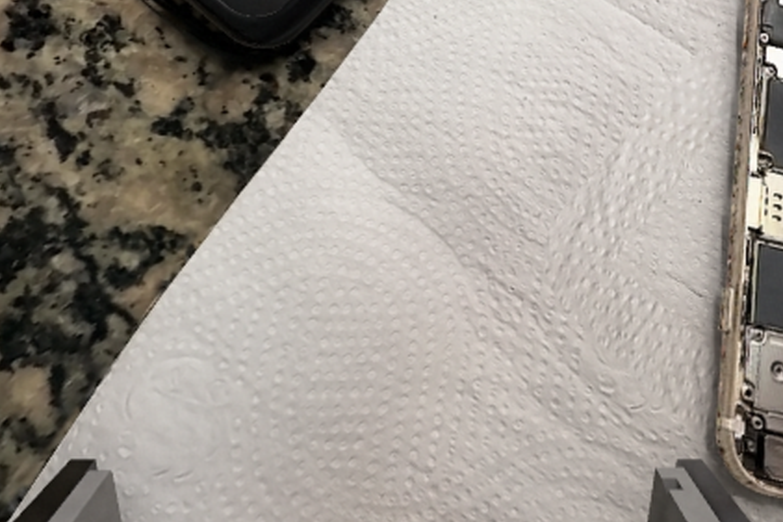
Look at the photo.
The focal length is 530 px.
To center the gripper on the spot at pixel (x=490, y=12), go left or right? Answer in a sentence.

Relative to the gripper, the spot at pixel (x=490, y=12) is on the right.

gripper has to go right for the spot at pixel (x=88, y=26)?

No

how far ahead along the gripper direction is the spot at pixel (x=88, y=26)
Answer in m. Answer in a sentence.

Measured along the approach axis, the fingertips are short of the spot at pixel (x=88, y=26) by 0.062 metres.

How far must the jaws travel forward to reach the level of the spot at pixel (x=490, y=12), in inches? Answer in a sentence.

The approach depth from the fingertips to the spot at pixel (x=490, y=12) is about 2.9 inches.

